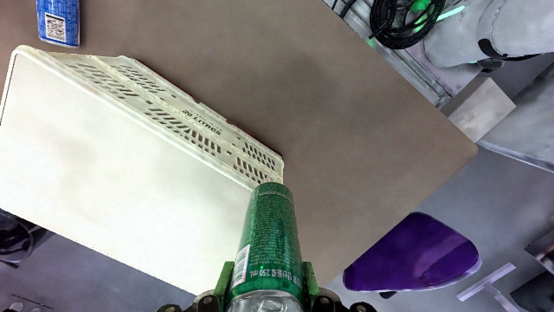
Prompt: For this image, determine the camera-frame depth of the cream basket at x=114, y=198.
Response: 30.1 cm.

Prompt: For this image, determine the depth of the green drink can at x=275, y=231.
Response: 15.7 cm.

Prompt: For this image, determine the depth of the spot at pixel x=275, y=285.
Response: 11.9 cm.

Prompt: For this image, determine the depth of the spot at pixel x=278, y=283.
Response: 12.0 cm.

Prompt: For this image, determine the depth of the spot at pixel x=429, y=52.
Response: 50.9 cm.

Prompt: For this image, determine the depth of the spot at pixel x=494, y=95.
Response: 118.4 cm.

